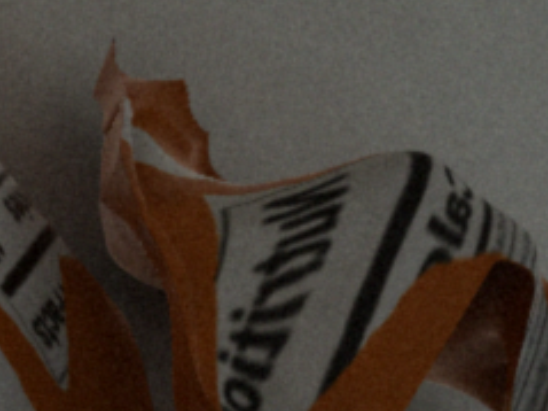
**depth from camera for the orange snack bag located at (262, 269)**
476 millimetres

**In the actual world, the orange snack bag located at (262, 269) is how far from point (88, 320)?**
31 millimetres

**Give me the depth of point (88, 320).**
488 millimetres

